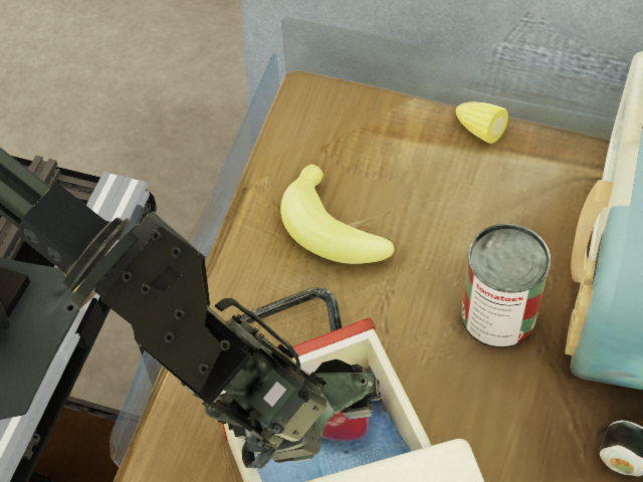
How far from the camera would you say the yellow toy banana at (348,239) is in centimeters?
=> 88.4cm.
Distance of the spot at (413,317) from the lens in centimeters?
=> 87.4cm.
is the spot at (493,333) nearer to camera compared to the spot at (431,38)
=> Yep.
